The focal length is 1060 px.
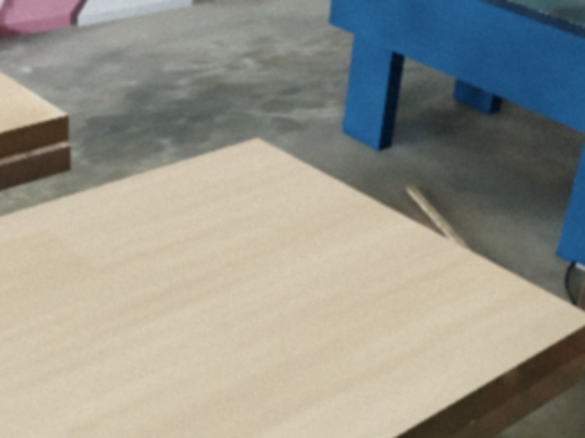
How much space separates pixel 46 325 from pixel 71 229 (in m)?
0.081

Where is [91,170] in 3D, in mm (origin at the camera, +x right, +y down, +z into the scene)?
(-498, -121, 2599)

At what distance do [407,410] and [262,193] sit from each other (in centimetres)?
18.2

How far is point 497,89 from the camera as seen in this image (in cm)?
237.1

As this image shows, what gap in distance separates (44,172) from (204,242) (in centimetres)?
17.1

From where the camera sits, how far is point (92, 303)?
46.0cm

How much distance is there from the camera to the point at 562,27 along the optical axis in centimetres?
222.1

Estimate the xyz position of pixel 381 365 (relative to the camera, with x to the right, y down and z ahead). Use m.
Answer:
(0.037, 0.061, 0.439)

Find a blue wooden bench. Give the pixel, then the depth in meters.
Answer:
(529, 71), 2.293 meters

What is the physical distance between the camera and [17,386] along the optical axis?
406 mm

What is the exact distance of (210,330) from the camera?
45.0 cm

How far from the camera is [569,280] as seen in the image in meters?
2.335

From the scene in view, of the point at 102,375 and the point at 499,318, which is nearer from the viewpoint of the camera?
the point at 102,375

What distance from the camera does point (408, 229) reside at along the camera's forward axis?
0.541 meters

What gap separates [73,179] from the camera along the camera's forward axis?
8.369 feet

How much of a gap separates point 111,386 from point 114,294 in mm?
65
